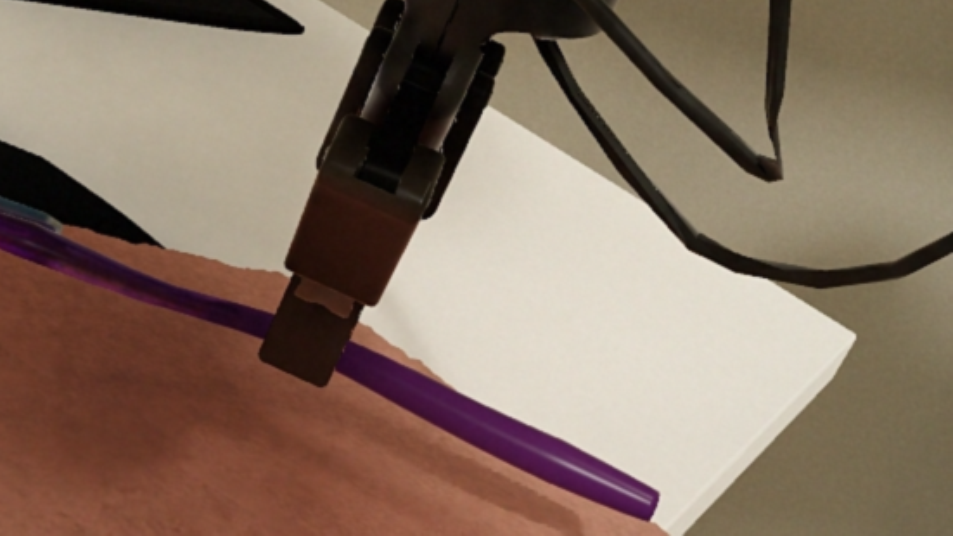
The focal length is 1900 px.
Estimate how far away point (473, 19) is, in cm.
45.8
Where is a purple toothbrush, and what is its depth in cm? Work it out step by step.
Position in the image: (620, 491)
Endpoints: (487, 454), (506, 415)
Size in pixels = √((506 − 487)² + (454 − 415)²) = 43 px
True size ≈ 1.2 cm
Distance = focal length × true size ÷ size in pixels = 1900 × 1.2 ÷ 43 = 53.0 cm
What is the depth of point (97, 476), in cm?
51.4
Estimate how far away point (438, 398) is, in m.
0.537
